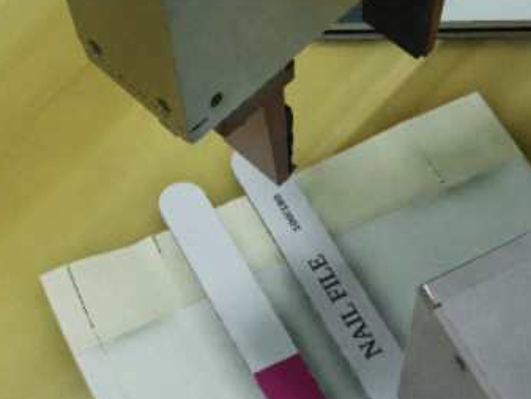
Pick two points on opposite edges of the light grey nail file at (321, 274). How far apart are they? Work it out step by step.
Real size: about 2.0 cm
Edge pixels: (301, 287), (344, 261)
Size in pixels = sqrt((344 - 301)^2 + (287 - 261)^2) = 50 px
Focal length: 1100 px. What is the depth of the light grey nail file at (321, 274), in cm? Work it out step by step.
Distance from the camera = focal length * real size / size in pixels = 1100 * 2.0 / 50 = 44.0 cm
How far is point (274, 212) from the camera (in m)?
0.430
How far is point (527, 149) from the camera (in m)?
0.431
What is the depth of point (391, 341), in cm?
40.4
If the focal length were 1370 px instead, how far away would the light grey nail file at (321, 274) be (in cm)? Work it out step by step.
Distance from the camera = focal length * real size / size in pixels = 1370 * 2.0 / 50 = 54.8 cm
